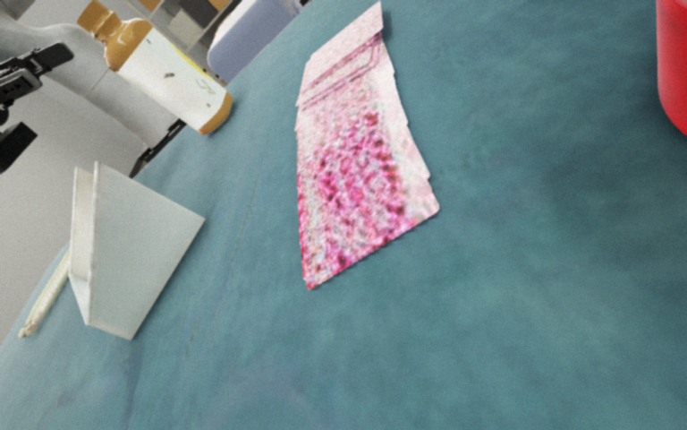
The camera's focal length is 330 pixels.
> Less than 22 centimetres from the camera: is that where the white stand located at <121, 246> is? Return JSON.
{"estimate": false}
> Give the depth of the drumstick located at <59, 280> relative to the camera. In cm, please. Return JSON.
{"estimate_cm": 59.3}
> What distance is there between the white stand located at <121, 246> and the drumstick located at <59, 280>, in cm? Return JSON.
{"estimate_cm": 45.1}
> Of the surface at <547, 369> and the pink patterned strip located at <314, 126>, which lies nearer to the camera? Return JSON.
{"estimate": "surface at <547, 369>"}
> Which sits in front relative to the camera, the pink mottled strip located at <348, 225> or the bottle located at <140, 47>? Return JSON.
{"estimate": "pink mottled strip"}
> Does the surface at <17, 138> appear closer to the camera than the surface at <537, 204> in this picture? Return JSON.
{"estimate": false}
